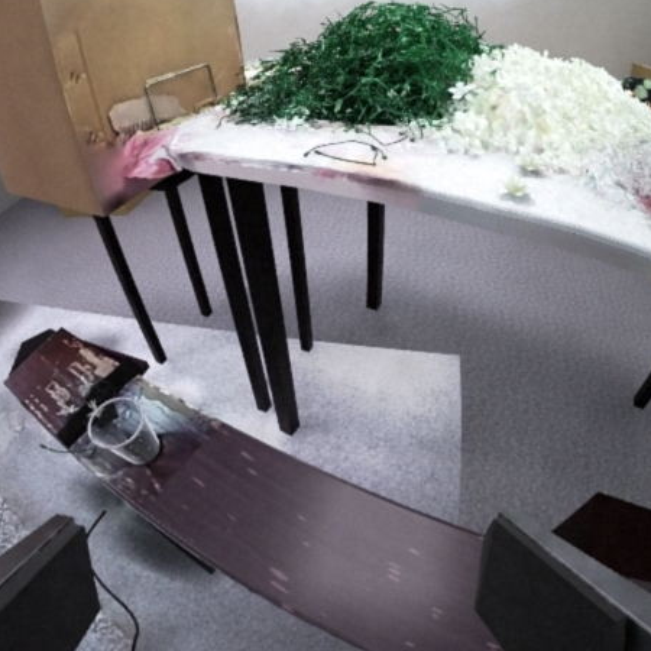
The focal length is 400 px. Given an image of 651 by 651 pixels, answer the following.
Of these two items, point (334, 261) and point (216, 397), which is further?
point (334, 261)

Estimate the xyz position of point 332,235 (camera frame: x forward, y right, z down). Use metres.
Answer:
(1.811, 0.033, -0.410)

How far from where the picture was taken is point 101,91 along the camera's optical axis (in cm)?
38.5

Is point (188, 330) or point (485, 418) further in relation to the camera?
point (188, 330)

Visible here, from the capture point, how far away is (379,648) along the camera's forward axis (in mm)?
291

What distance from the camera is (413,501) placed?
0.917 meters

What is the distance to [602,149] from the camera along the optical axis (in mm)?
331

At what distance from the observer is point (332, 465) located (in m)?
1.003

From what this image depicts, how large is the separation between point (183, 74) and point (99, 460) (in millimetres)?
563

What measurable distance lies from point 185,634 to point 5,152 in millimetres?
1054

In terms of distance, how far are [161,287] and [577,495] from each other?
1658mm

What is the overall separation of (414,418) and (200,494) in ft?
2.571

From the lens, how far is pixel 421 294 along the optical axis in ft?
4.848

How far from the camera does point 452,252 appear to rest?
166.9 cm

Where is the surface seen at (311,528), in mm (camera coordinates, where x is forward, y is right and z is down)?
(386, -9, 212)

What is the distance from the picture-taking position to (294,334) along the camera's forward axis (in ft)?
4.447

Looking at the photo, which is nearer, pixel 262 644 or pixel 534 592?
pixel 534 592
